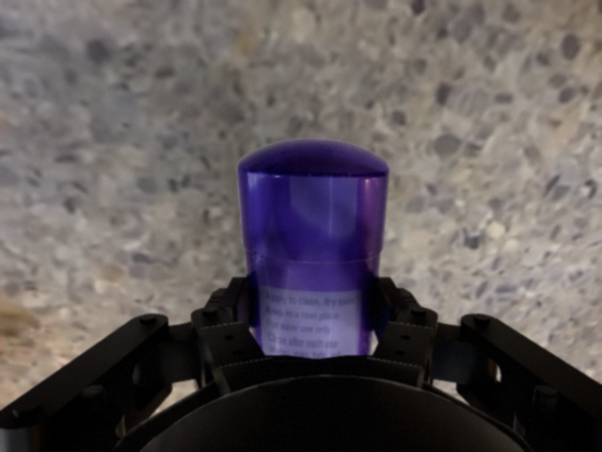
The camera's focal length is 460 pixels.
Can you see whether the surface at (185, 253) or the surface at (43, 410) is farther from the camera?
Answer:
Looks like the surface at (185, 253).
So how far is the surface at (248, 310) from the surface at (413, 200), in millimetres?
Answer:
Somewhere around 109 mm.
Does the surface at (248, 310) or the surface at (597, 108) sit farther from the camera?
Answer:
The surface at (597, 108) is further.
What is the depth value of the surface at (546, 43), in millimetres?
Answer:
Approximately 217 mm.
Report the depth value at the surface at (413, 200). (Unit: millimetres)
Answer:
Approximately 242 mm.
